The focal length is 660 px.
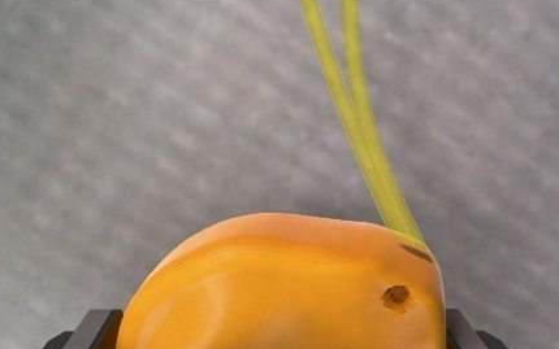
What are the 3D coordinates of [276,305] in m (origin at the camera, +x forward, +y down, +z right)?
(0.121, 0.024, -0.001)

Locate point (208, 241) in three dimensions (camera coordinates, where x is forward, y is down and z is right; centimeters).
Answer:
(12.8, 1.3, -1.4)

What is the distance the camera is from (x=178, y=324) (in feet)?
0.41

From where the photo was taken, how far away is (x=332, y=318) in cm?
12.2

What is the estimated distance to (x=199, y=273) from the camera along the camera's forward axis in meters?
0.12

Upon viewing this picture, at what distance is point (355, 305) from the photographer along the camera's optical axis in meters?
0.12

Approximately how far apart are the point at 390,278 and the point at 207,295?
0.111 feet

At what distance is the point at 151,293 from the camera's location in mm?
126

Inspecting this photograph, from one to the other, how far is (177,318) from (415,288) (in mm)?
44

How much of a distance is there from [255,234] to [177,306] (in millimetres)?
20

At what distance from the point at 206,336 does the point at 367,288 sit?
3.1cm

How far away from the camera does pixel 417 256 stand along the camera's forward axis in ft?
0.43

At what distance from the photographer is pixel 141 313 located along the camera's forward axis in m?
0.13

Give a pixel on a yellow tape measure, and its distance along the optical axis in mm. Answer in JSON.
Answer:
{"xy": [259, 292], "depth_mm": 121}

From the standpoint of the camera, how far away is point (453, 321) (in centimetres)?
14.0
